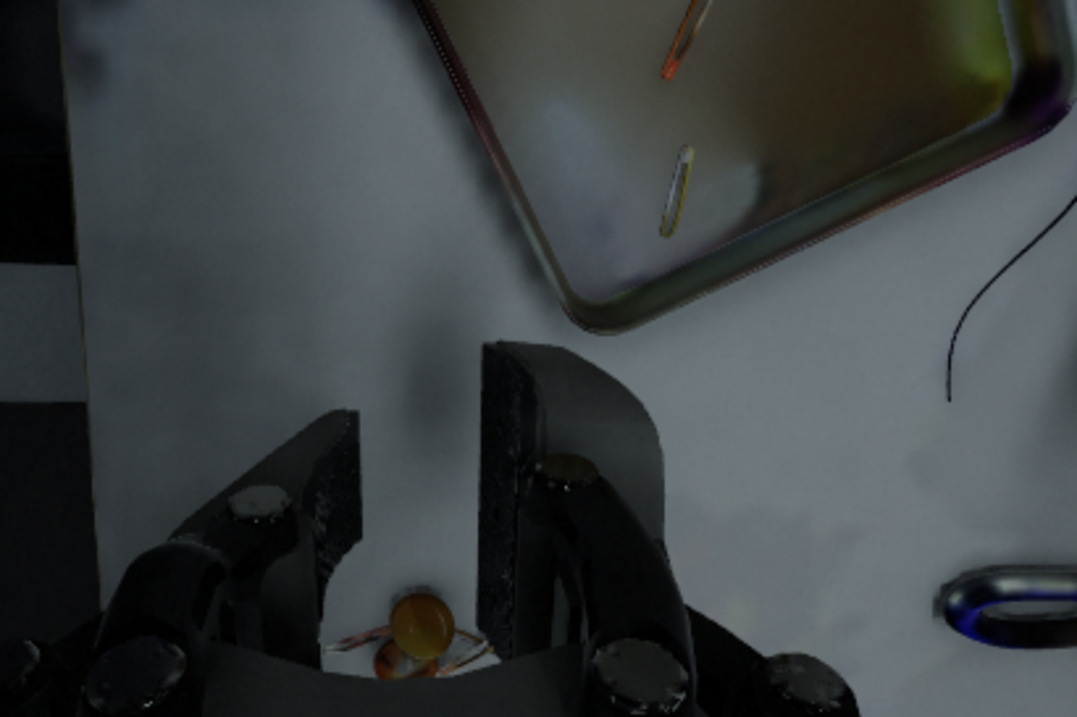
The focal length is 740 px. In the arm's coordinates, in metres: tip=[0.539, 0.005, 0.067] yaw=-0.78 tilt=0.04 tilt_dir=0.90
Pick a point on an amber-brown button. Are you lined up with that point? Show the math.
Amber-brown button: pixel (421, 629)
Spot straight below the gripper: (428, 354)
Gap right in the picture ≈ -0.003 m
Gap up in the picture ≈ -0.081 m
Picture right, in the arm's axes = (cos(yaw), sin(yaw)) = (cos(-0.78), sin(-0.78)) = (0.711, -0.703)
Picture up, in the arm's axes = (-sin(yaw), cos(yaw)) = (0.703, 0.711)
Move = gap right · picture right + gap up · picture up = -0.003 · (0.711, -0.703) + (-0.081) · (0.703, 0.711) = (-0.059, -0.055) m
New position = tip + move = (0.539, 0.005) + (-0.059, -0.055) = (0.480, -0.050) m
Distance to move = √((-0.059)² + (-0.055)²) = 0.081 m
Lined up (within 0.02 m)? 0.081 ≥ 0.02, so no
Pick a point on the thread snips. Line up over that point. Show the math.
Thread snips: pixel (989, 586)
Spot straight below the gripper: (428, 354)
Gap right in the picture ≈ 0.158 m
Gap up in the picture ≈ -0.067 m
Picture right, in the arm's axes = (cos(yaw), sin(yaw)) = (cos(-0.78), sin(-0.78)) = (0.711, -0.703)
Picture up, in the arm's axes = (-sin(yaw), cos(yaw)) = (0.703, 0.711)
Move = gap right · picture right + gap up · picture up = 0.158 · (0.711, -0.703) + (-0.067) · (0.703, 0.711) = (0.065, -0.159) m
New position = tip + move = (0.539, 0.005) + (0.065, -0.159) = (0.604, -0.154) m
Distance to move = √(0.065² + (-0.159)²) = 0.172 m
Lined up before moving (within 0.02 m)? 0.172 ≥ 0.02, so no
